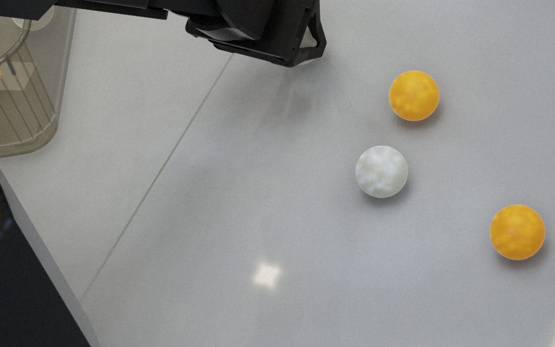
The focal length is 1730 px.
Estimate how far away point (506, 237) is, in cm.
124.7
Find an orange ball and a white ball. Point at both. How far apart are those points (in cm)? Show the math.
Orange ball: at (409, 103), depth ≈ 136.8 cm
White ball: at (372, 167), depth ≈ 132.3 cm
Difference across the image ≈ 6.0 cm
Depth difference = 136.8 - 132.3 = 4.5 cm
Distance = √(difference across the image² + depth difference²) = √(6.0² + 4.5²) = 7.5 cm
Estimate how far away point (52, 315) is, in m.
1.145
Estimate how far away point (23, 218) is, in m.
1.158
